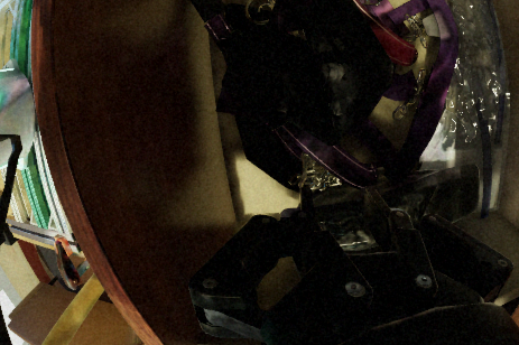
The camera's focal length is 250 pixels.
how far forward must the claw go to be level with the black bag at (336, 18)
Answer: About 2.3 cm, forward only.
how far forward must the claw go to be level with the purple straps at (344, 165)
Answer: About 4.0 cm, forward only.
how far forward must the claw go to be level with the point at (394, 196)
Answer: About 1.8 cm, forward only.
how far forward must the claw go to be level with the point at (353, 12)
Answer: About 2.3 cm, forward only.
Looking at the gripper, is the purple straps at (344, 165) off to its left or its right?
Answer: For the purple straps at (344, 165), it's right.
Gripper needs to go left or right to reach the point at (353, 12)?
Answer: The answer is right.
Which way should the end effector shift to line up with the point at (394, 196), left or right?
Answer: The point at (394, 196)? right.
With depth held fixed, what translation aligns the gripper with the black bag at (336, 18)?
Answer: The move is 0.1 cm to the right and 12.9 cm up.
